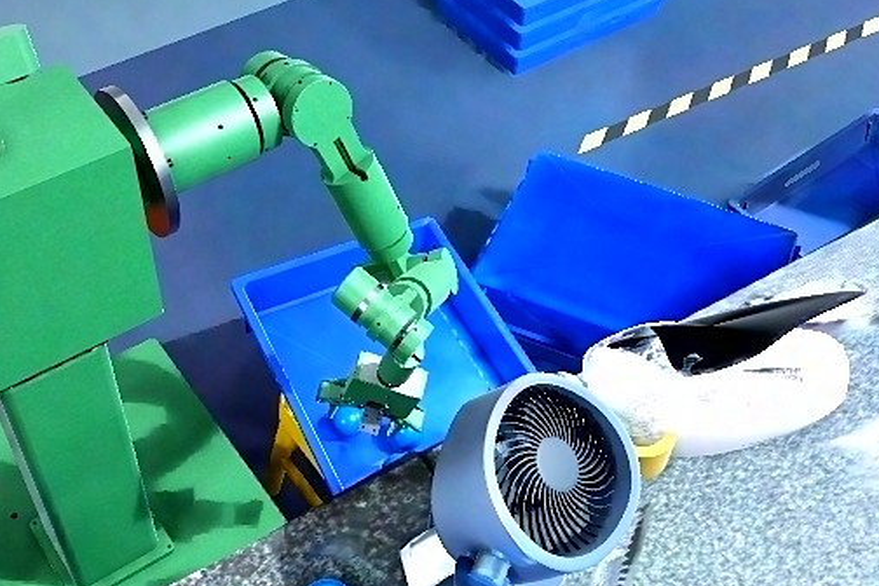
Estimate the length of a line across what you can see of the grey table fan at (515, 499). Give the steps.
Real span ~ 20.6 cm
Opposite edges: (445, 436), (591, 568)
Span in pixels = sqrt((591 - 445)**2 + (568 - 436)**2) = 197 px
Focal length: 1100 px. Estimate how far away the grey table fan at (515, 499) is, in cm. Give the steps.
Distance = focal length * real span / span in pixels = 1100 * 20.6 / 197 = 115.0 cm
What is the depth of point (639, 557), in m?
1.36
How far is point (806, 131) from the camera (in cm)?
305.2
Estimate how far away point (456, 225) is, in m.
2.77
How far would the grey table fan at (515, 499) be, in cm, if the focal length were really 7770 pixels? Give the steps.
Distance = focal length * real span / span in pixels = 7770 * 20.6 / 197 = 812.5 cm
